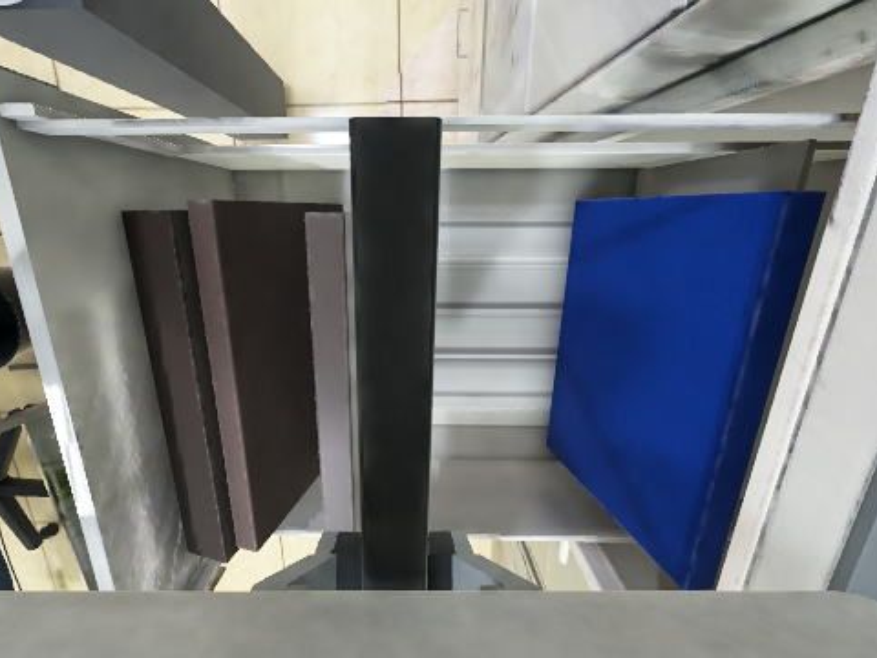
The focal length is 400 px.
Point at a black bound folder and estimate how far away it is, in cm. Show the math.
Location: (406, 253)
Endpoints: (356, 353), (434, 353)
Span in the image = 434 − 356 = 78 px
Actual span ≈ 1.5 cm
Distance = focal length × actual span ÷ span in the image = 400 × 1.5 ÷ 78 = 7.7 cm
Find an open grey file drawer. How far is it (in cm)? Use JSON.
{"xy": [126, 494], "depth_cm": 29.6}
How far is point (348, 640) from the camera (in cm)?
6.6
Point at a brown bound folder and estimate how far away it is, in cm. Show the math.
Location: (192, 445)
Endpoints: (153, 210), (221, 562)
Span in the image = √((221 − 153)² + (562 − 210)²) = 359 px
Actual span ≈ 30.0 cm
Distance = focal length × actual span ÷ span in the image = 400 × 30.0 ÷ 359 = 33.4 cm
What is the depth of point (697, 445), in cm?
32.4
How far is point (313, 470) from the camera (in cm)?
45.2
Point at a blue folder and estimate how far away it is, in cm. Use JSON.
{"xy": [667, 344], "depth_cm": 34.7}
